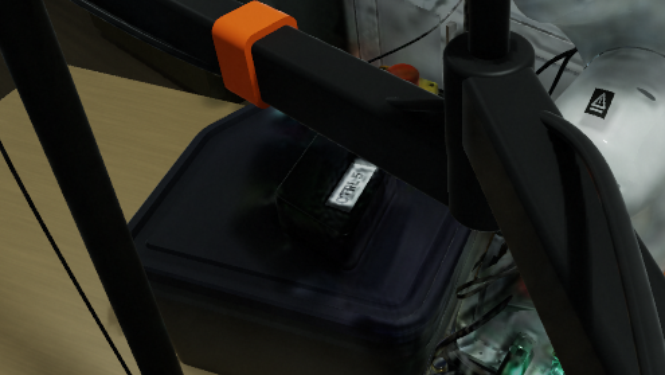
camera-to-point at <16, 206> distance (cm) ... 120.2
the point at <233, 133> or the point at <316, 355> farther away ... point at <233, 133>
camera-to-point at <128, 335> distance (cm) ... 64.1
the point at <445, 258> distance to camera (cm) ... 76.8
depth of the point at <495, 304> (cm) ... 83.0
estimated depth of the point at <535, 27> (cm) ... 148.4
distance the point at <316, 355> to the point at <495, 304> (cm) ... 19.7
